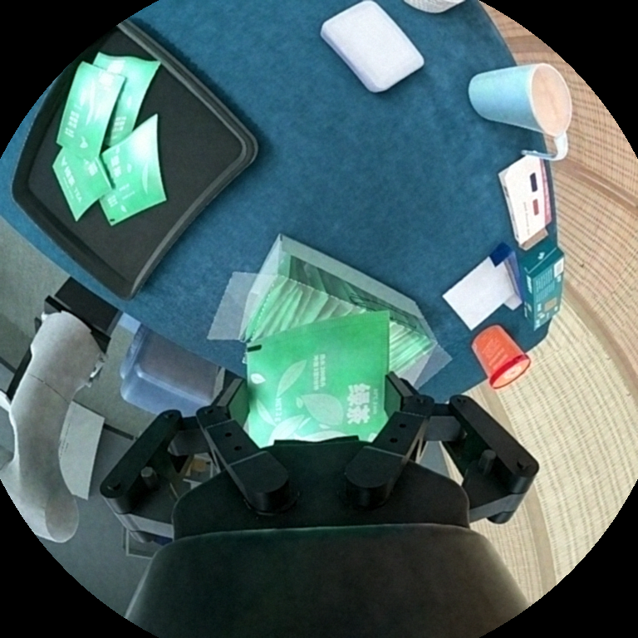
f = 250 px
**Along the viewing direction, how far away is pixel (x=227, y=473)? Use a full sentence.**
Seen from the camera, pixel (x=227, y=473) lies at a depth of 6.2 centimetres.

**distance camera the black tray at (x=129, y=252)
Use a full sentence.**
The black tray at (x=129, y=252) appears at a camera distance of 25.5 centimetres.

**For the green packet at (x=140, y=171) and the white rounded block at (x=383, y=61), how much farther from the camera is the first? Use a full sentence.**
The depth of the green packet at (x=140, y=171) exceeds that of the white rounded block at (x=383, y=61) by 5.7 centimetres.

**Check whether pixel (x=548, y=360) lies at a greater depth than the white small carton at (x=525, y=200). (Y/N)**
Y

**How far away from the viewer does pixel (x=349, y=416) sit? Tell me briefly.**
Pixel (x=349, y=416) sits 13.8 centimetres from the camera.

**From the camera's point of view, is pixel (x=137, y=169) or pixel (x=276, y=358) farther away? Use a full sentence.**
Of the two, pixel (x=276, y=358) and pixel (x=137, y=169), the farther is pixel (x=137, y=169).

